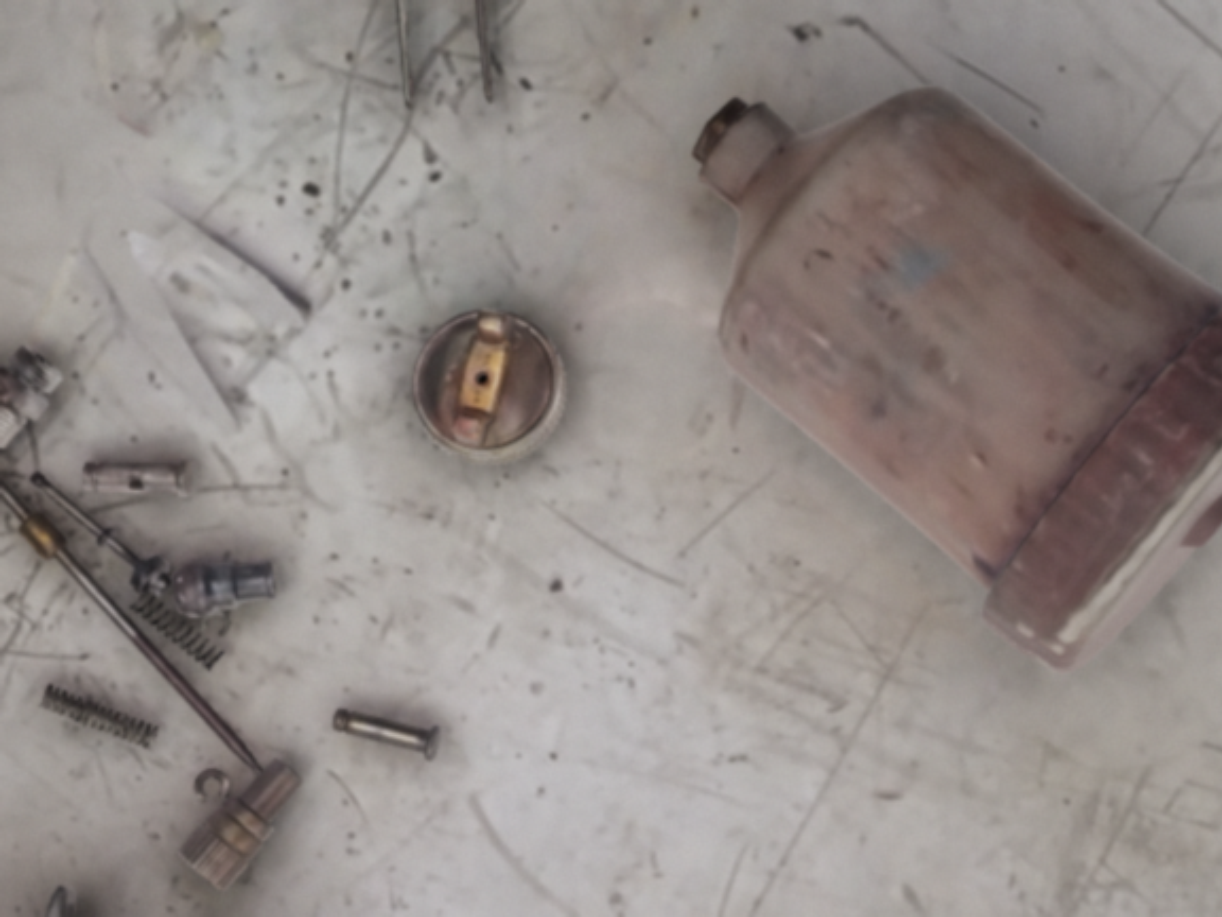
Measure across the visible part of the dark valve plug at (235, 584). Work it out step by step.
Actual size ≈ 2.4 cm
Endpoints: (174, 592), (275, 579)
Size in the image = √((275 - 174)² + (592 - 579)²) = 102 px
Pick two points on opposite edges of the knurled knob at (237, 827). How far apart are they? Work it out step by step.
Actual size ≈ 3.2 cm
Endpoints: (199, 873), (288, 766)
Size in the image = √((288 - 199)² + (873 - 766)²) = 139 px
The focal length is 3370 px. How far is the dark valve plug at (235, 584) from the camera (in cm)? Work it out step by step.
Distance = focal length · actual size / size in the image = 3370 · 2.4 / 102 = 79.3 cm
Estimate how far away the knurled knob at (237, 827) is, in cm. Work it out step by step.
Distance = focal length · actual size / size in the image = 3370 · 3.2 / 139 = 77.6 cm
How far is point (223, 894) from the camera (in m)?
0.806
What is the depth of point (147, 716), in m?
0.811
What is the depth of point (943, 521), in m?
0.753
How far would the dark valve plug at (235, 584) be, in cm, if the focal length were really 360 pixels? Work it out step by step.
Distance = focal length · actual size / size in the image = 360 · 2.4 / 102 = 8.5 cm
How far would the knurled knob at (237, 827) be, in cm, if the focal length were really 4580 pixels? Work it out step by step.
Distance = focal length · actual size / size in the image = 4580 · 3.2 / 139 = 105.4 cm
